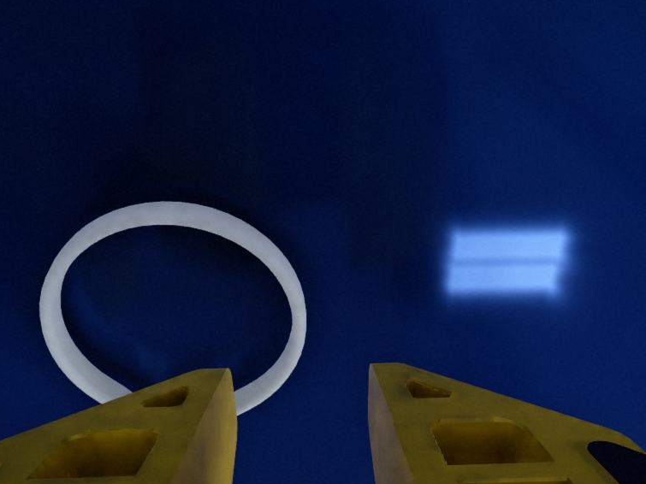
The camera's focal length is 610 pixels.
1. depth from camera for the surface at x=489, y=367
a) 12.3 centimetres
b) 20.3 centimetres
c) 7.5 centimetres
a
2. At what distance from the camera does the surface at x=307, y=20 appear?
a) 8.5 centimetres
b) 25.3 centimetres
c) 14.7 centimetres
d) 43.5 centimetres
a
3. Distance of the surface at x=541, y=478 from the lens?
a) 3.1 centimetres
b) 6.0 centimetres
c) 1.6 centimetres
b
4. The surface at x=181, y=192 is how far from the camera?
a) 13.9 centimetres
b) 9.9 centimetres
b
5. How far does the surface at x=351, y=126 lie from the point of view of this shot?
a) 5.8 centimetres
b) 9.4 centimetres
b
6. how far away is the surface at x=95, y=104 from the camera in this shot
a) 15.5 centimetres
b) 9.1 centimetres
b
